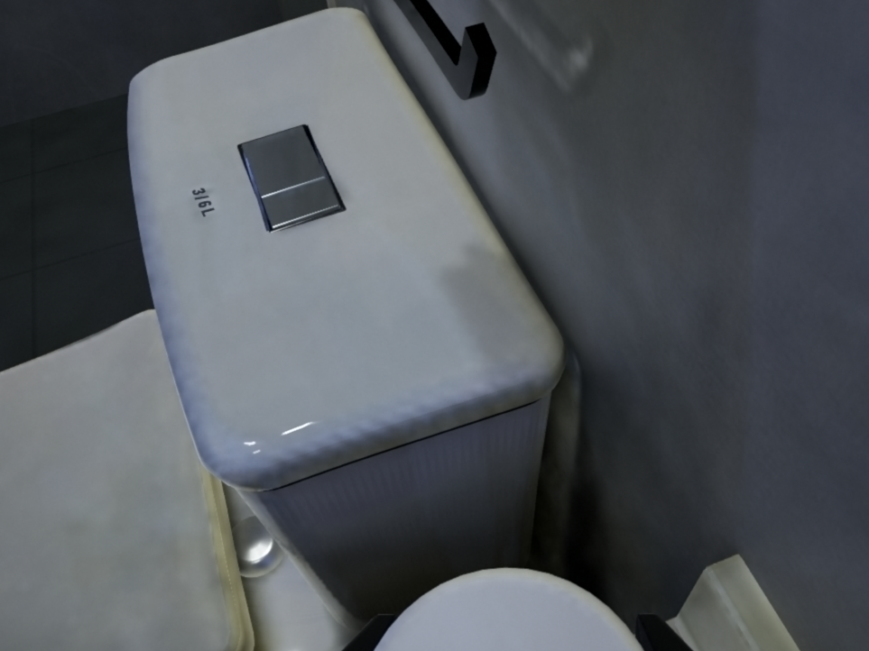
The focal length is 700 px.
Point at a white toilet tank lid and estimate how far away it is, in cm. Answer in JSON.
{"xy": [414, 333], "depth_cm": 34.2}
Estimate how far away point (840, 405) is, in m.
0.16
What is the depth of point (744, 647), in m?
0.22
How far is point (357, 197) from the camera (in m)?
0.40
